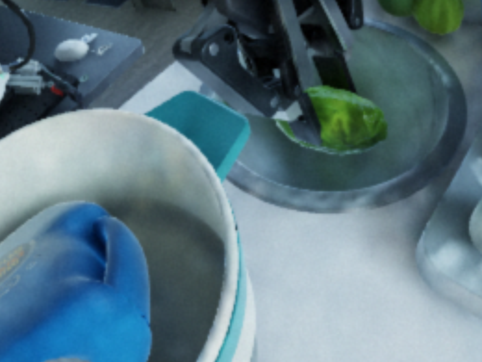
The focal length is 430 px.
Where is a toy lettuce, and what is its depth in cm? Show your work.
Position in the image: (347, 132)
Opposite edges: (324, 152), (340, 89)
Apparent size = sqrt((340 - 324)^2 + (152 - 89)^2) = 65 px
True size: about 4.0 cm
Distance = focal length * true size / apparent size = 430 * 4.0 / 65 = 26.5 cm
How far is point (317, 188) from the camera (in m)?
0.281
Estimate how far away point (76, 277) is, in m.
0.103
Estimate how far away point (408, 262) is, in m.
0.176
